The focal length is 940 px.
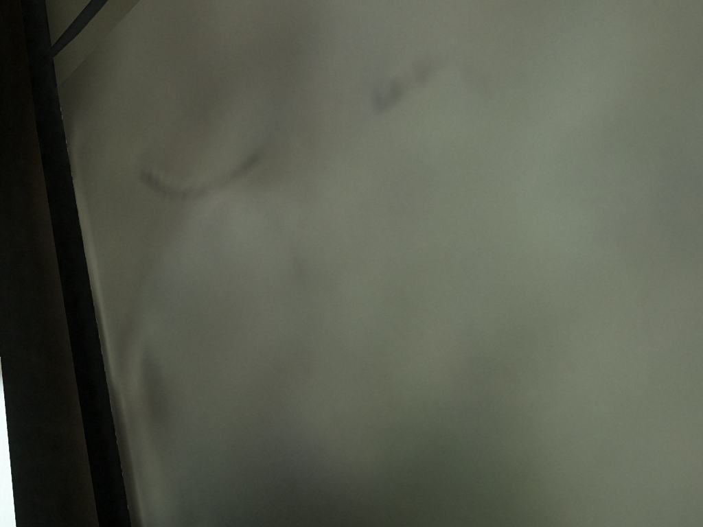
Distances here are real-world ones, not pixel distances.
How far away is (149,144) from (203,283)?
1.332 feet

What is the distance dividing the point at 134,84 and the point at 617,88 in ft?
4.20

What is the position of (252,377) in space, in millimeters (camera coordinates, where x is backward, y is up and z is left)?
(-1868, -226, 197)

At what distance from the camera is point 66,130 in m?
2.46

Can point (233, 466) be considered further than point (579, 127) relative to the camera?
Yes

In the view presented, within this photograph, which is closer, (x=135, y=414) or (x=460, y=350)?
(x=460, y=350)

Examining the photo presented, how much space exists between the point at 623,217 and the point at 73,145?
156.1 centimetres

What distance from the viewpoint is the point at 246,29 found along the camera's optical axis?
199.5 centimetres

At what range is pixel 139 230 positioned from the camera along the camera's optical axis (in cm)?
218.9

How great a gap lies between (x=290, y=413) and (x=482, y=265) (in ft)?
1.67

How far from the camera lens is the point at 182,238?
6.792 feet

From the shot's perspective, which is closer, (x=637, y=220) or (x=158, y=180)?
(x=637, y=220)

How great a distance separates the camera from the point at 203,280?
6.579ft

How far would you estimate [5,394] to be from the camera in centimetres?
215.5

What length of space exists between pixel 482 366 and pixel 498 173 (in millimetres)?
311

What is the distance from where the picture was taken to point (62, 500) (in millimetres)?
2138

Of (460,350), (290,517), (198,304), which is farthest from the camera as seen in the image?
(198,304)

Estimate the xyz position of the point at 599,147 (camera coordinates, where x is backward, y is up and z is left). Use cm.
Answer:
(-139.5, 17.2, -36.9)

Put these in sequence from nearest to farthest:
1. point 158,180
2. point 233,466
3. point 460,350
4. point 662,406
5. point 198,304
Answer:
point 662,406 → point 460,350 → point 233,466 → point 198,304 → point 158,180

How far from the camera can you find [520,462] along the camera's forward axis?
1432 millimetres

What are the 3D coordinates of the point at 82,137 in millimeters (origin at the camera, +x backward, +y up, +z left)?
(-2403, 322, 687)

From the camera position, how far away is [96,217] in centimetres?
232.0

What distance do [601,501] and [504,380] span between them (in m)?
0.23
